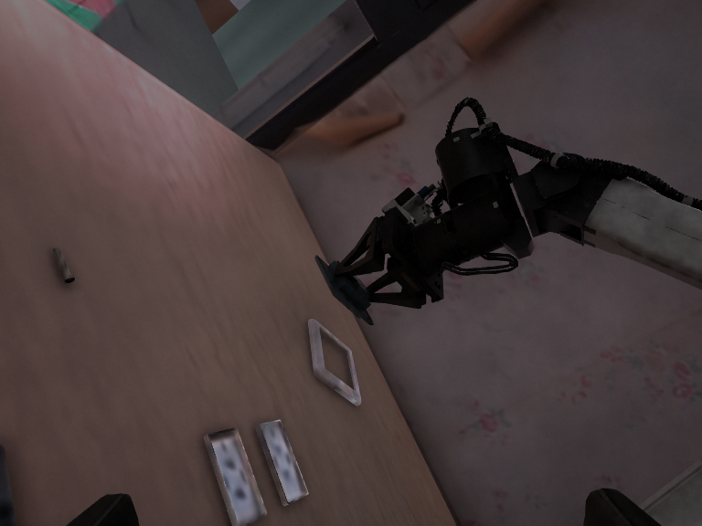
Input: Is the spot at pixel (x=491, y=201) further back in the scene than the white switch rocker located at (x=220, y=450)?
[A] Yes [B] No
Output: [A]
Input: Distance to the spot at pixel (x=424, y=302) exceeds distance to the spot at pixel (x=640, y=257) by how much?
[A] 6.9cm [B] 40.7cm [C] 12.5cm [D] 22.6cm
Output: [C]
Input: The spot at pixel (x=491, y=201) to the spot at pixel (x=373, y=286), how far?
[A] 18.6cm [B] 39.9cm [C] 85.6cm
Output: [A]
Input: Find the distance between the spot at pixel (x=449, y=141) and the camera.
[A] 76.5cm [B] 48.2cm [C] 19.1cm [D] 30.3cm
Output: [B]
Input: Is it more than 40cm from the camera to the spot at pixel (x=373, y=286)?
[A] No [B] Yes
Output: [B]
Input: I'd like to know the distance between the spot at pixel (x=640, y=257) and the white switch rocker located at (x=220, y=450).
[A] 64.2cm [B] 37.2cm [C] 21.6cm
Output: [B]
